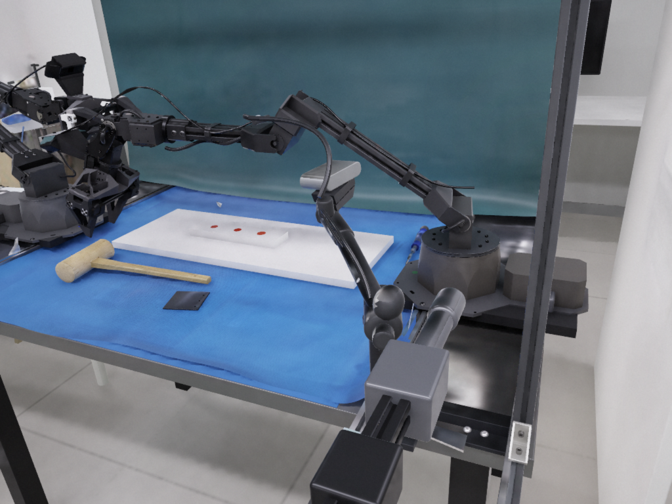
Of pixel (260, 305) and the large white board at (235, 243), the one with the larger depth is the large white board at (235, 243).
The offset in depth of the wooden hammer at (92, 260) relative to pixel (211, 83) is -0.345 m.
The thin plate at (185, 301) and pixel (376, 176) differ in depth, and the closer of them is the thin plate at (185, 301).
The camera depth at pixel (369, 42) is 1.176 m.
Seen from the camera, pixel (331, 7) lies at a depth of 1.177 m.
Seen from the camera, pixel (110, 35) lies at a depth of 1.439 m.
